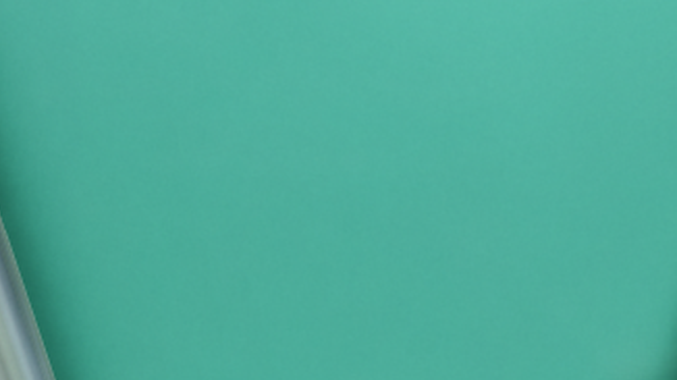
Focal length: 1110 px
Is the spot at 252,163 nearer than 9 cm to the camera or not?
no

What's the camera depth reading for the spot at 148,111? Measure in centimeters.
19.4

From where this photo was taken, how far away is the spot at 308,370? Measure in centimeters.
21.9

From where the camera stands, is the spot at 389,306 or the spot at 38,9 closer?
spot at 38,9

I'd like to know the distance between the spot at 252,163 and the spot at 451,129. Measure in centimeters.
3.6

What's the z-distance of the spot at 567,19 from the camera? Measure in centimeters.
19.5

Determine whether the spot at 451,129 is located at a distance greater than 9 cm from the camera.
yes

